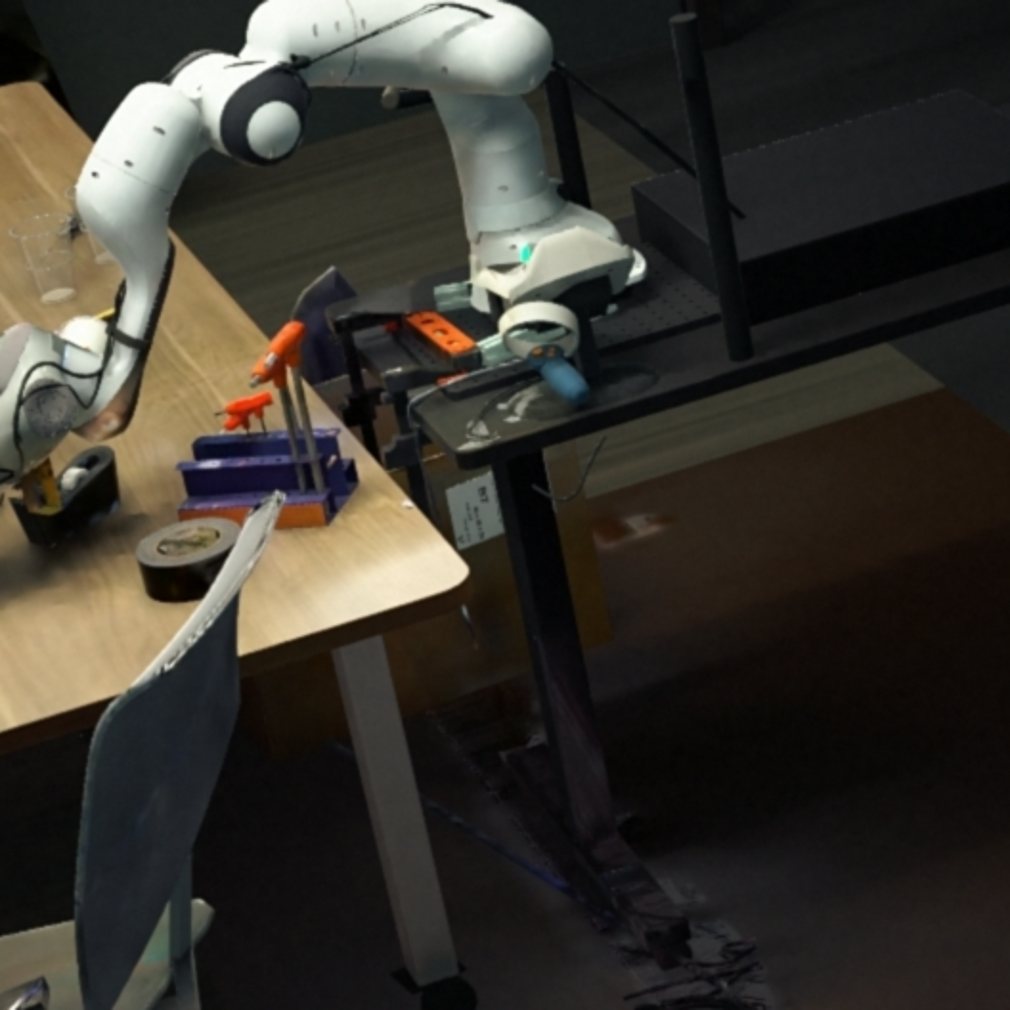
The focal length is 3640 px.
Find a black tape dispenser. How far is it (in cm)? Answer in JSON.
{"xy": [92, 496], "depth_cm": 450.3}
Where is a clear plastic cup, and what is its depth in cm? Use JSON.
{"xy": [48, 238], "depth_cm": 522.4}
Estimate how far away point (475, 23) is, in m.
4.35
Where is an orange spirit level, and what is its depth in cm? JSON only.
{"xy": [463, 351], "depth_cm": 445.9}
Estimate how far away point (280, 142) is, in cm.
423.7
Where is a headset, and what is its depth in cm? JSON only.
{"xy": [572, 266], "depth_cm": 427.8}
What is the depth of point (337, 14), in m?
4.30
